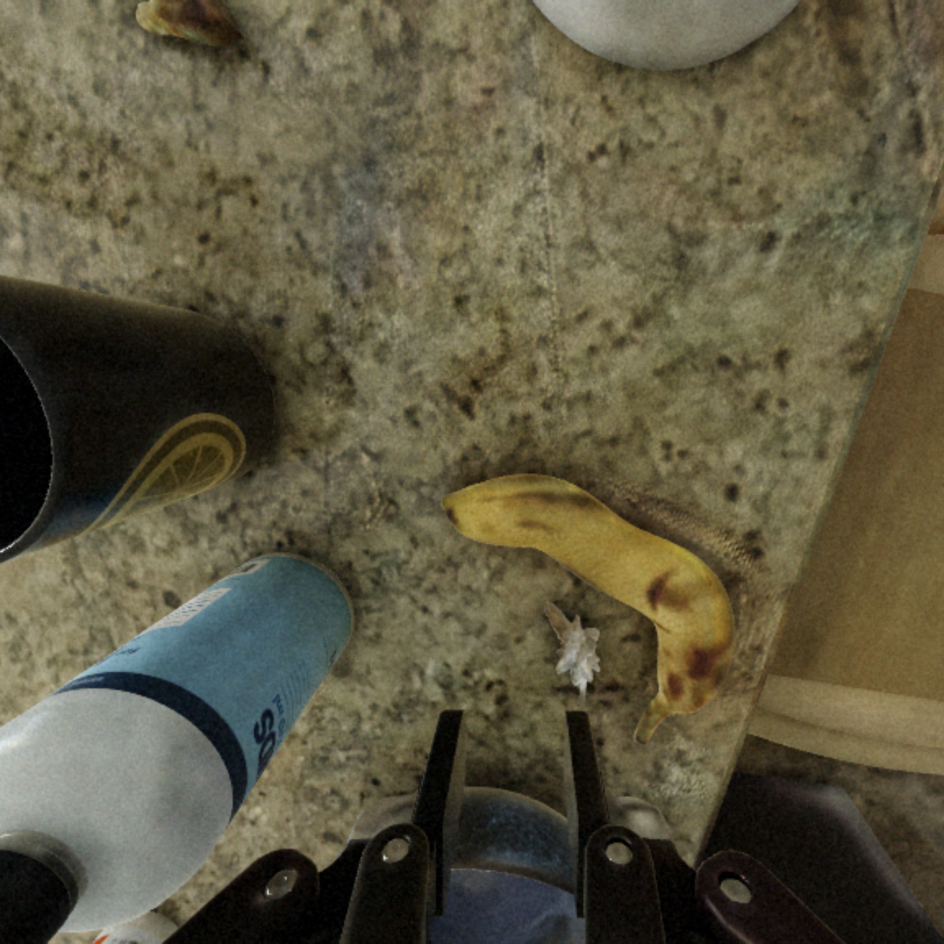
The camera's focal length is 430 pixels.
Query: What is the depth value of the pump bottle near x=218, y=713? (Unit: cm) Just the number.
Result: 13.2
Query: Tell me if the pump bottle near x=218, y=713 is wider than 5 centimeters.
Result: yep
